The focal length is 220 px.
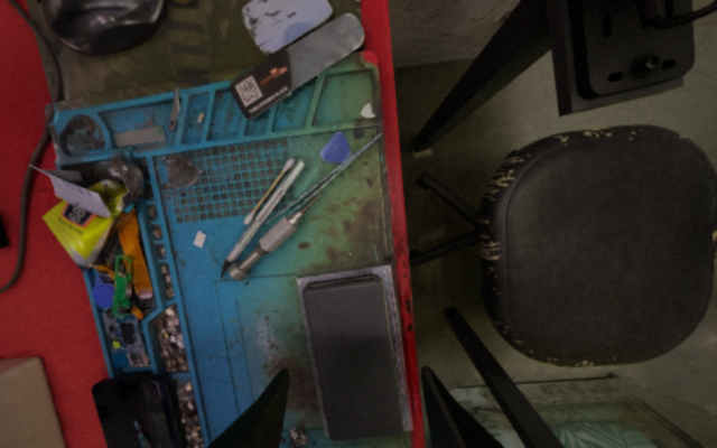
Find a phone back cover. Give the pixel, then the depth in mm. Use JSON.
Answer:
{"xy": [345, 357], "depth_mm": 201}

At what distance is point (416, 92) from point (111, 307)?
0.866m

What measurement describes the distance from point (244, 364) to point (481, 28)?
887 mm

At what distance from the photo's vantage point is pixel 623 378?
32.69 inches

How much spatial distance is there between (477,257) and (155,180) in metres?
0.876

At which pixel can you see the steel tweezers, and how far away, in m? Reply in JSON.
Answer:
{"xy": [344, 166], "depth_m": 0.189}

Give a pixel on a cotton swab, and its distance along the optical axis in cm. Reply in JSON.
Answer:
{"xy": [290, 159], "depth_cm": 19.3}

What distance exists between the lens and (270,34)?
0.620 ft

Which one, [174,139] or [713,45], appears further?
[713,45]

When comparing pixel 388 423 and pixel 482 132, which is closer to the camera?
pixel 388 423

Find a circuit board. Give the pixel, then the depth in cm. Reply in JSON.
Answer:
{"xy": [131, 334], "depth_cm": 21.6}

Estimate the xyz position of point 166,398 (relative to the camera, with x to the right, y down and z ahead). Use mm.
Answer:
(-190, 172, 220)

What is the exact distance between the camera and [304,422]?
0.232 metres

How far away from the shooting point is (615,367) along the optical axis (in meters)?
0.827

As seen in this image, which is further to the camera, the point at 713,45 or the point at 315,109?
the point at 713,45

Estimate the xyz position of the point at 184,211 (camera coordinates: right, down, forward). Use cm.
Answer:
(-16.6, -1.2, 21.1)

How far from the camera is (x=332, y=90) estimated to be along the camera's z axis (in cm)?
19.1

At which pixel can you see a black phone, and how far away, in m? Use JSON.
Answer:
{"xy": [150, 412], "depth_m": 0.218}

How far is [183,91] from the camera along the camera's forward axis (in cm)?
19.2

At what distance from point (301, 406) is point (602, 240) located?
1.743 feet

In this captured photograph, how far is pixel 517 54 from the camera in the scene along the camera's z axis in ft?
0.779

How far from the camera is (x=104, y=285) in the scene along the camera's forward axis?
0.702 feet

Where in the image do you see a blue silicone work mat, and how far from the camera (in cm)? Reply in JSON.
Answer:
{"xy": [235, 336], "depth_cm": 22.3}
